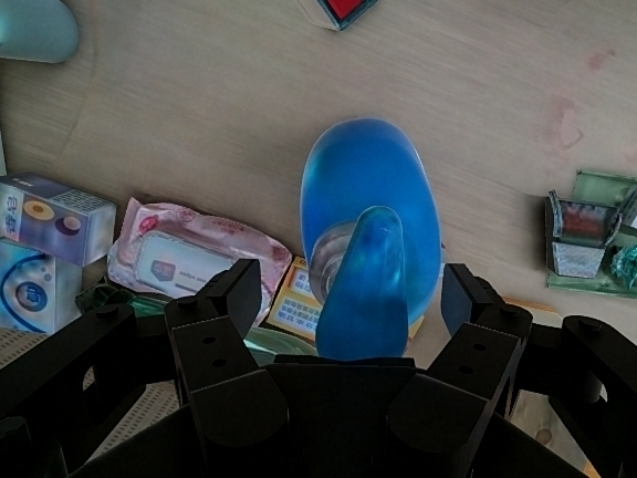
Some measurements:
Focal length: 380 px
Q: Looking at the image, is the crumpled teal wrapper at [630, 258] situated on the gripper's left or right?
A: right
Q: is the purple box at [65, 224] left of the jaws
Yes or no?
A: yes
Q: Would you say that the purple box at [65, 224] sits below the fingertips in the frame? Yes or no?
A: no
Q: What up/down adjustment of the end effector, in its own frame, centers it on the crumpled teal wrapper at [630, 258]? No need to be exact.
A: down 0.06 meters
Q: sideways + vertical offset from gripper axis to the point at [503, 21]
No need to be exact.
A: right 0.13 meters, up 0.15 meters
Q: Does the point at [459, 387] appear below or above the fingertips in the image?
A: below
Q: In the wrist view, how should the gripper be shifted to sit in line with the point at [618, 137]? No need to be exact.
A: right 0.25 meters, up 0.05 meters
